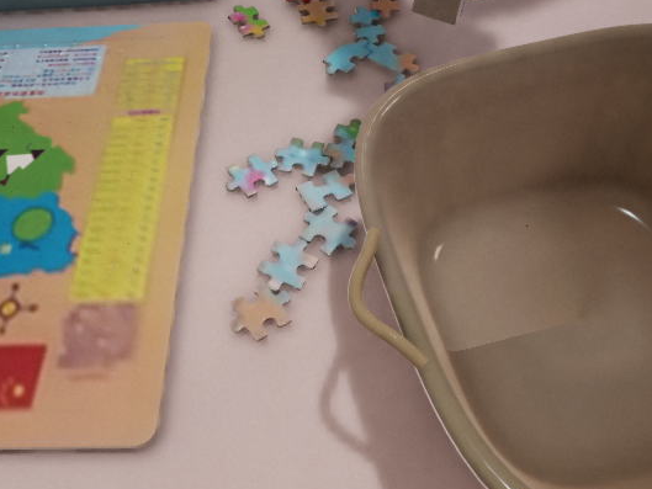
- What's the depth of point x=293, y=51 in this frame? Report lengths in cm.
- 40.6 cm
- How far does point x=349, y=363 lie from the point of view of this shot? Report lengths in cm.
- 28.0 cm
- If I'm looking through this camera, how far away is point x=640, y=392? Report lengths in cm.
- 26.5 cm
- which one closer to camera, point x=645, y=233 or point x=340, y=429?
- point x=340, y=429
